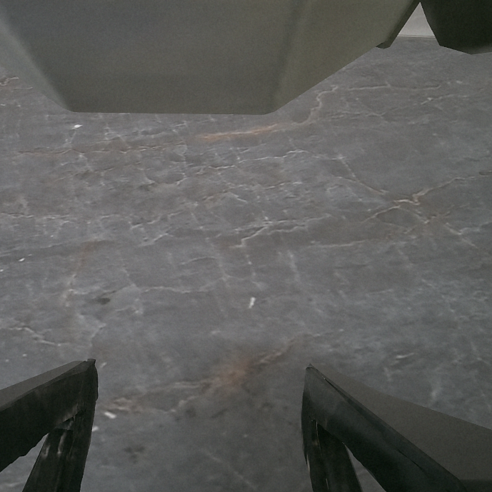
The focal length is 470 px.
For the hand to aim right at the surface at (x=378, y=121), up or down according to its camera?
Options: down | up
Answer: up
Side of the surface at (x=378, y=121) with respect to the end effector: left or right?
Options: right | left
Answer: right
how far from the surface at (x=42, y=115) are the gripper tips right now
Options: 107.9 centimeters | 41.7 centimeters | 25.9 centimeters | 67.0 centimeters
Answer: 25.9 centimeters
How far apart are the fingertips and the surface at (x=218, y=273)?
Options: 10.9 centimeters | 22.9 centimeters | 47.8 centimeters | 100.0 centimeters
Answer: 10.9 centimeters
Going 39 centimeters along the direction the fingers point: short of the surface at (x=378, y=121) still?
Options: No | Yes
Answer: No
